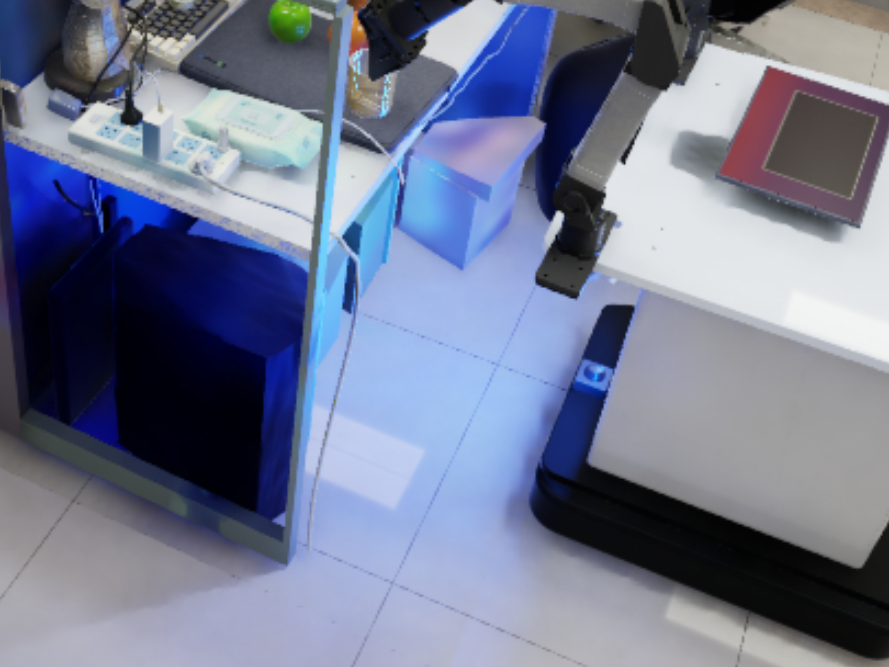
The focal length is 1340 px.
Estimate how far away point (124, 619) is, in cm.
230.4
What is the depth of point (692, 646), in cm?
234.5
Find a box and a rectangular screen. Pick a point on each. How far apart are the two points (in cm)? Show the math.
Box: pixel (453, 181), depth ≈ 293.3 cm
Rectangular screen: pixel (784, 123), depth ≈ 220.4 cm
Offset across the image ≈ 48.0 cm
Depth offset = 293.3 - 220.4 = 72.9 cm
Straight-line distance = √(offset across the image² + depth offset²) = √(48.0² + 72.9²) = 87.3 cm
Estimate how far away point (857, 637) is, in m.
2.287
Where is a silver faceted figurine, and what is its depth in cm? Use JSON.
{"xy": [77, 62], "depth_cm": 217.3}
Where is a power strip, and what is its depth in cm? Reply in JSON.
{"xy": [102, 119], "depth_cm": 212.0}
